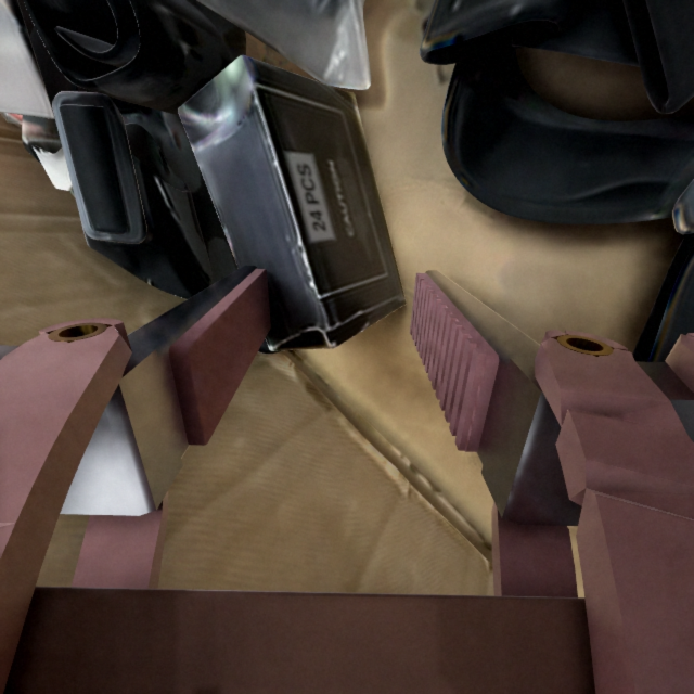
The surface at x=31, y=254 is more remote from the camera than the surface at x=454, y=30 by 6.6 cm.
Along the camera's viewing axis, the surface at x=88, y=290 is 13.0 cm out.
The small dark box located at x=288, y=217 appears at a camera distance of 9.2 cm.
The Euclidean distance from the small dark box located at x=288, y=217 to the surface at x=31, y=254 measures 10.9 cm.
